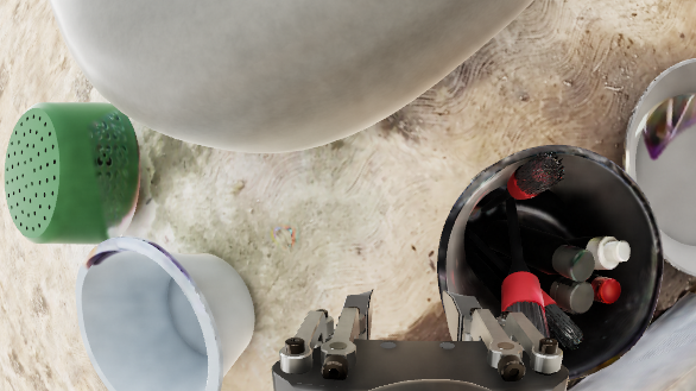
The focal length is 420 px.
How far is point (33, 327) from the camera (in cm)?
61.9
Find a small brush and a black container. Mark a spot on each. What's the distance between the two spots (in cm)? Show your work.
Small brush: pixel (529, 185), depth ≈ 26.9 cm
Black container: pixel (537, 258), depth ≈ 33.8 cm
Offset in the image plane ≈ 6.3 cm
Depth offset = 33.8 − 26.9 = 6.9 cm
Total distance = √(offset in the image plane² + depth offset²) = √(6.3² + 6.9²) = 9.3 cm
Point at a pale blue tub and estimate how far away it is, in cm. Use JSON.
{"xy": [135, 290], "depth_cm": 46.7}
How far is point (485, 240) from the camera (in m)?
0.444
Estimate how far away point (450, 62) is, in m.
0.327
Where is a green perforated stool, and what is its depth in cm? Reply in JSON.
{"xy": [45, 185], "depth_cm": 37.1}
